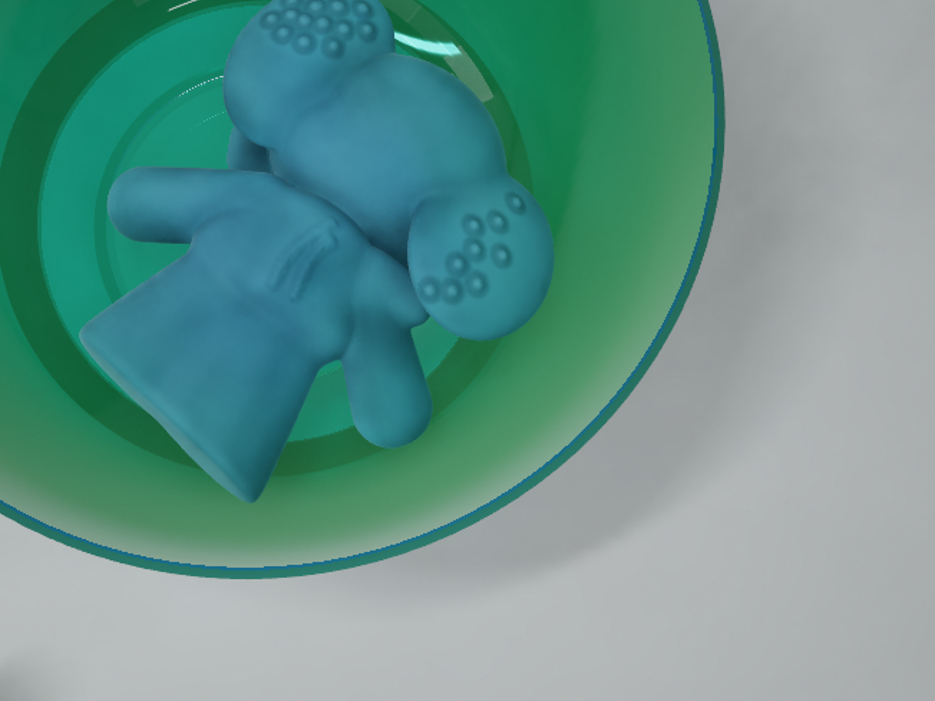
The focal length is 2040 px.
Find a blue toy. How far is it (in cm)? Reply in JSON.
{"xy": [354, 250], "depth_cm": 36.7}
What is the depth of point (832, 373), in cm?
40.2
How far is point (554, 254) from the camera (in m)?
0.381
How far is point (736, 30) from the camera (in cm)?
41.6
